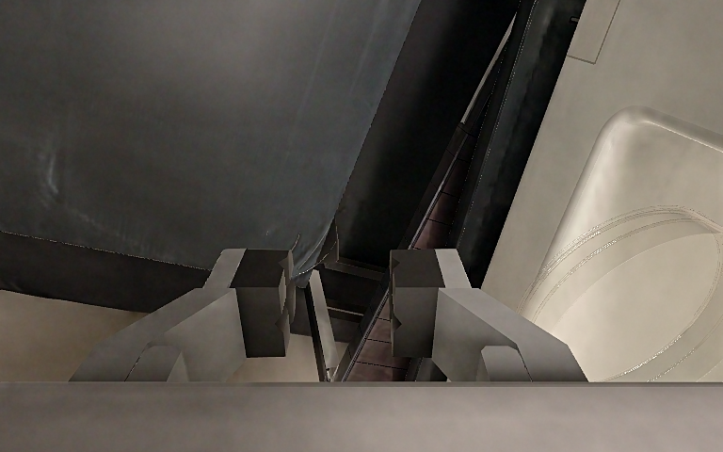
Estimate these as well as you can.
[request] Move the end effector until it points at pixel (672,84) — how far in each direction, sideways and vertical in inches? Return JSON. Count right and down as positive.
[reply] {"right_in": 3.4, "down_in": -1.5}
[request] How far must the end effector move forward until its tips are level with pixel (208,32) in inches? Return JSON.
[reply] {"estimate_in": 4.1}
[request] Is the arm lined up on pixel (311,177), give or take 0.5 in? Return JSON.
[reply] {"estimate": false}
[request] How much up or down, in gripper terms, separates the jaws' aim from pixel (208,32) in inches? Return JSON. Use signs: + is down.
[reply] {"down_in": -1.7}
[request] Could you work out how far sideways the hand has to go to line up with pixel (208,32) in inches? Return JSON. Count right as positive.
[reply] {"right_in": -2.2}
